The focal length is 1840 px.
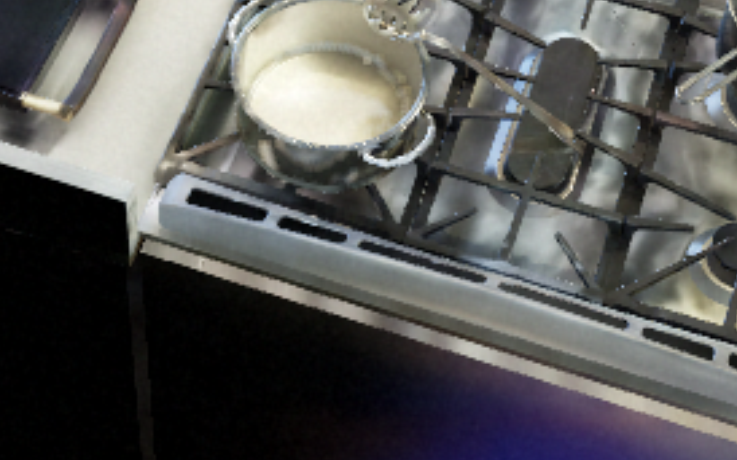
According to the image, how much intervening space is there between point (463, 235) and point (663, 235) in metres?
0.22

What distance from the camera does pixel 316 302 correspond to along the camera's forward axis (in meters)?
1.99

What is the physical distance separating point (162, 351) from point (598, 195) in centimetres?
54.5

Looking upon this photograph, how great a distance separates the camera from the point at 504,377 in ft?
6.50

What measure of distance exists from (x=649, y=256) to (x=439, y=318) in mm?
266

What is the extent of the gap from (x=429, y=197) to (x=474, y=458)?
1.097 feet

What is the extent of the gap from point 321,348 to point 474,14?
426mm

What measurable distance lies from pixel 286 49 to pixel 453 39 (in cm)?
23.9

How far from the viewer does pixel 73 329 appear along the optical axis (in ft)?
7.11

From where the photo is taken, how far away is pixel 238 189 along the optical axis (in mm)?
1975

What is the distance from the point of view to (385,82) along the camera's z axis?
2053mm

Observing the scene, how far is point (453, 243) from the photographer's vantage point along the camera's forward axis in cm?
204.0

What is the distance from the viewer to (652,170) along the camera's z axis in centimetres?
201.9

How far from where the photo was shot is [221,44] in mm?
2076

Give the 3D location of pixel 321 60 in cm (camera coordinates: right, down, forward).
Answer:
(-5.3, -19.1, 206.4)

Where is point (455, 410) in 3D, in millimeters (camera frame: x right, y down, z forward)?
(97, 200, 2073)

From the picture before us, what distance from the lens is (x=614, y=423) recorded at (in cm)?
198.5

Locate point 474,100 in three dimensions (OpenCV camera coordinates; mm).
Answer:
(124, -151, 2149)
